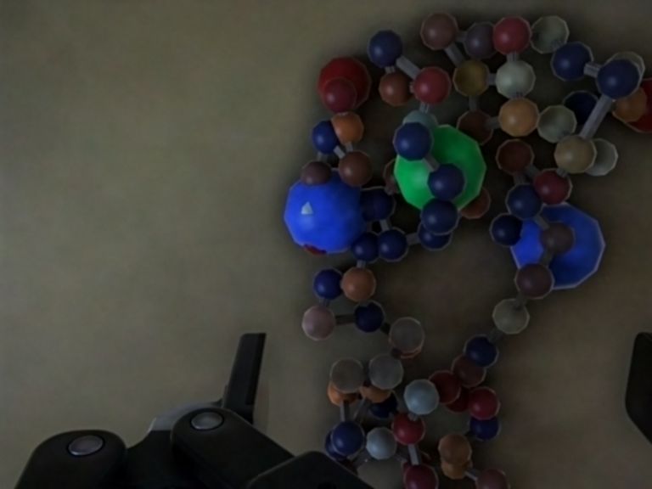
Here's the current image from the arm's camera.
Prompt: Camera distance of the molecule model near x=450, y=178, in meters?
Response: 0.141 m.

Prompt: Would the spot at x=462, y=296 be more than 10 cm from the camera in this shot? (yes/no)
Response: Yes.

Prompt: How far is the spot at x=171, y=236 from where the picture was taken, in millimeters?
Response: 173 mm.

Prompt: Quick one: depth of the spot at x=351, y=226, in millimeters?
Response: 160 mm.

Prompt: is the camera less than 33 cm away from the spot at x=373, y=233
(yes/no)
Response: Yes.

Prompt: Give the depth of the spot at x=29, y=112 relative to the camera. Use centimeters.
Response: 16.4 cm.

